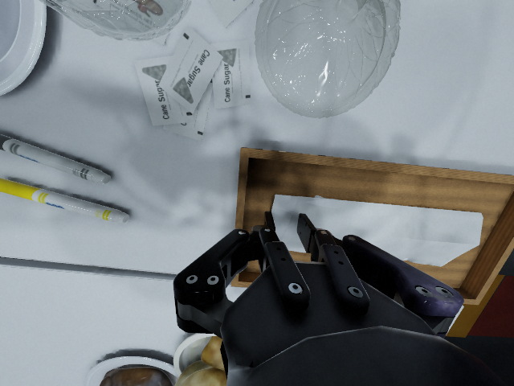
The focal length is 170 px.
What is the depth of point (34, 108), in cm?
16.5
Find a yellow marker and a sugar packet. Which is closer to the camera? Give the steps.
Yellow marker: pixel (75, 207), depth: about 17.9 cm
Sugar packet: pixel (226, 83), depth: about 15.7 cm
Comparison: 15.7 < 17.9
Closer: sugar packet
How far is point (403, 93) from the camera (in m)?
0.163
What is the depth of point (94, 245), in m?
0.209
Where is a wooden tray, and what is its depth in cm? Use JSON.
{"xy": [491, 259], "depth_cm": 19.5}
